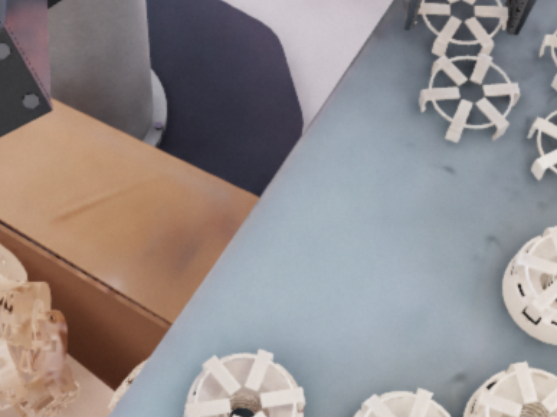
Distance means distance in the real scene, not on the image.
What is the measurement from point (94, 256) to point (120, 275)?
32 mm

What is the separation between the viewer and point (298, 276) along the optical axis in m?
0.654

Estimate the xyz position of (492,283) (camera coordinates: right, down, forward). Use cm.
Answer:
(12.9, 4.5, 66.0)

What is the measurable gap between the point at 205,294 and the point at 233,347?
0.037 metres

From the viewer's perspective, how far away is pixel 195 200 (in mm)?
1090

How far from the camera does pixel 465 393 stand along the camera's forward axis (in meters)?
0.627

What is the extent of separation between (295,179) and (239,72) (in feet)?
2.661

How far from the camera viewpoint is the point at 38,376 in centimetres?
105.0

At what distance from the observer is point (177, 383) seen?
2.033 feet

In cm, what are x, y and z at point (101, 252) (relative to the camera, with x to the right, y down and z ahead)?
(-16.9, 4.2, 105.3)

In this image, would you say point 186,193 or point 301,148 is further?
point 186,193

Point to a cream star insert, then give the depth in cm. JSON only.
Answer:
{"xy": [197, 409], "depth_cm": 58.2}

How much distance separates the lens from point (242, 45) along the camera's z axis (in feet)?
4.911

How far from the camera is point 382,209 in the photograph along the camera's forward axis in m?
0.678

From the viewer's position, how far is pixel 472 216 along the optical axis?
680 millimetres

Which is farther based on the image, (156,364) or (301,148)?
(301,148)

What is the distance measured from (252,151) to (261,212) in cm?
75.4

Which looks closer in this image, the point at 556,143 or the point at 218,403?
the point at 218,403
